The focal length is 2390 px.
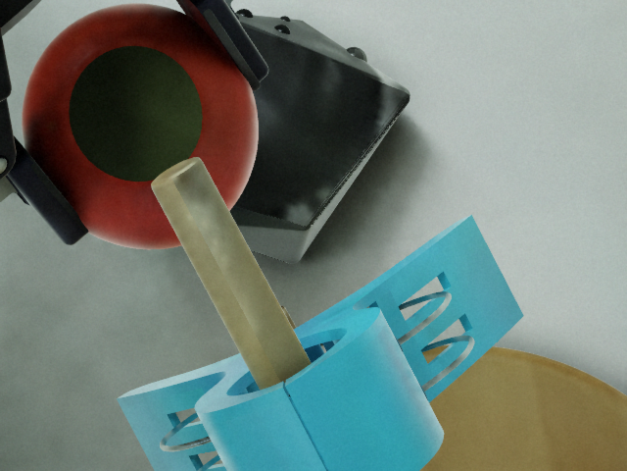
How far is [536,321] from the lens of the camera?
68.7 centimetres

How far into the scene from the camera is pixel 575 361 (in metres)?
0.684

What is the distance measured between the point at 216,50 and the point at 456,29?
150 millimetres

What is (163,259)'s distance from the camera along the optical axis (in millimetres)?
697

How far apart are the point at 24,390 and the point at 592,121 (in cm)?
18.2

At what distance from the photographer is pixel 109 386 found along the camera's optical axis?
69.2cm

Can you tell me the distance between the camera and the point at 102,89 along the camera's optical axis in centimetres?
55.9

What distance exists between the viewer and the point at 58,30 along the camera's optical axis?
709 millimetres

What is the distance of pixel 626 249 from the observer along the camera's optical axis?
68.8 cm

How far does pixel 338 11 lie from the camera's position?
704mm

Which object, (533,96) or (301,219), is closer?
(301,219)

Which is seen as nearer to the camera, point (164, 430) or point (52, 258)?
point (164, 430)

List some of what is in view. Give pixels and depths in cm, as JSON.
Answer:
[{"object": "blue clothes peg", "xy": [387, 391], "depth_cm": 36.4}]

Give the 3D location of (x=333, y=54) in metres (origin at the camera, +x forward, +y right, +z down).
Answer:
(0.672, 0.006, -0.051)

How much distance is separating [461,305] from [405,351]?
2.7cm

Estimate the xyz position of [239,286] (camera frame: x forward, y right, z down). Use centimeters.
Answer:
(35.4, -1.1, 0.7)

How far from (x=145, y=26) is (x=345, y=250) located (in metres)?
0.148
